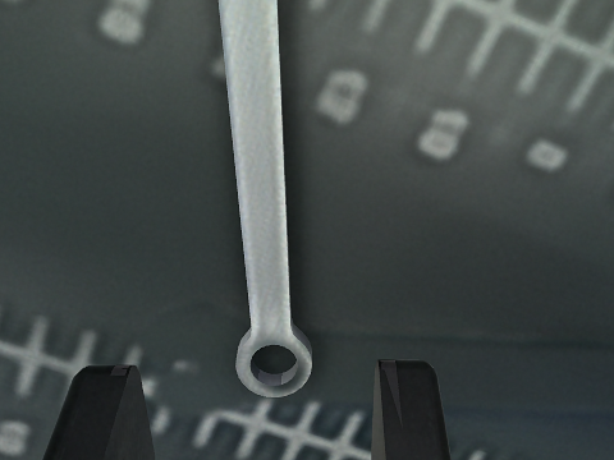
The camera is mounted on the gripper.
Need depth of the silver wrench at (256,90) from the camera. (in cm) 13.6 cm, roughly.
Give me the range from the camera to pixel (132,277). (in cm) About 15.9 cm from the camera.
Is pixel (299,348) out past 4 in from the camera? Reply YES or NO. YES
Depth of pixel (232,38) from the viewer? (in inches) About 5.2 in.
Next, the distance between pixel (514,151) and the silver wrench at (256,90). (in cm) Roughly 4.9 cm in a straight line.
